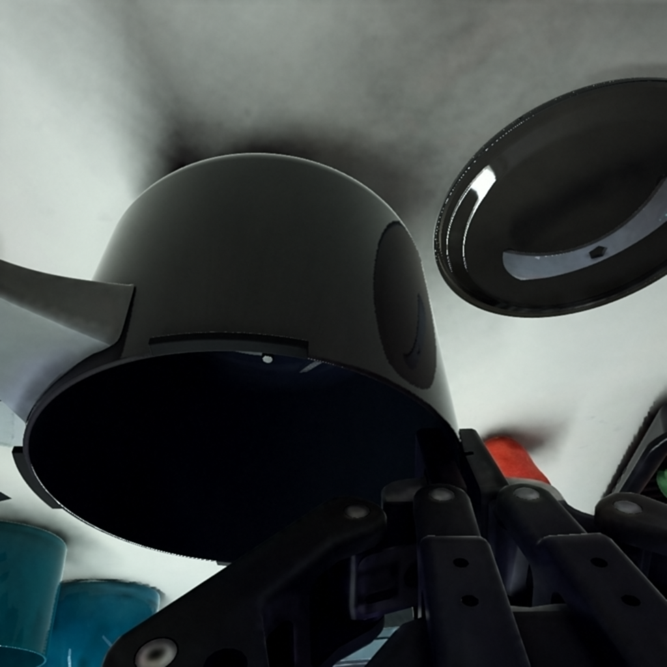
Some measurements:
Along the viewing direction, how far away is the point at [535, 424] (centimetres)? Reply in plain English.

From where the picture was taken, the point at [535, 424] is about 36.1 centimetres away.

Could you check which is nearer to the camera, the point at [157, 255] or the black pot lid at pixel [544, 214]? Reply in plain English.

Of the point at [157, 255] and the black pot lid at pixel [544, 214], nearest the camera position is the point at [157, 255].

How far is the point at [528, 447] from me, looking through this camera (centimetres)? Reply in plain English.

The point at [528, 447] has a depth from the camera of 38.6 centimetres.

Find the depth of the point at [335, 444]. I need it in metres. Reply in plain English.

The distance from the camera to the point at [335, 444] is 0.221 metres.

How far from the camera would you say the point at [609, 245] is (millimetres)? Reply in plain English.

Looking through the camera, the point at [609, 245] is about 211 millimetres away.

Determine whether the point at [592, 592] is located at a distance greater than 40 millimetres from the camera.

yes

